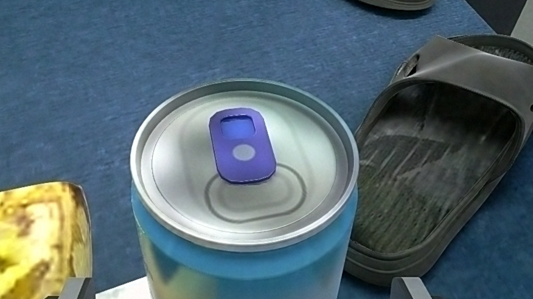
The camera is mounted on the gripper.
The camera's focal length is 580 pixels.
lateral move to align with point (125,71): Left: 3.5 in.
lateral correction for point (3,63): Left.
